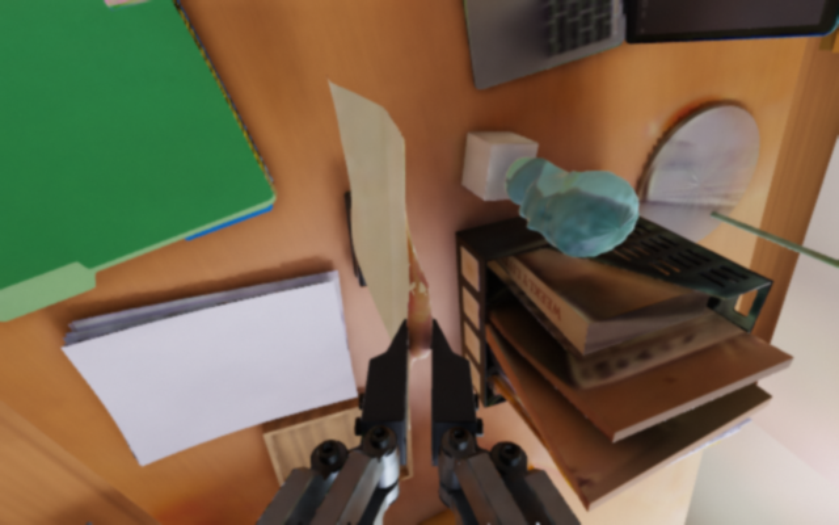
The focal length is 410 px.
Question: What's the horizontal offset of the white sheets at [290, 284] from the tool tip in this view (cm)?
Answer: left 16.6

Question: What's the camera's distance to the white sheets at [290, 284] (cm)? Digits only.
Answer: 52.8

Question: Specify the displacement of the fingertips to the brown slab at [719, 364], resolved along the gripper's left-right, up-down and forward-back axes. (Unit: cm)
Answer: right 30.6 / down 18.9 / forward 17.5

Question: Which of the book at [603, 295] and the teal head sculpture at [608, 198] sits nearer to my fingertips?
Answer: teal head sculpture

Question: Is the white paper sheet at [247, 343] still farther away than 40 centimeters along the line the tool tip is pointing?
Answer: No

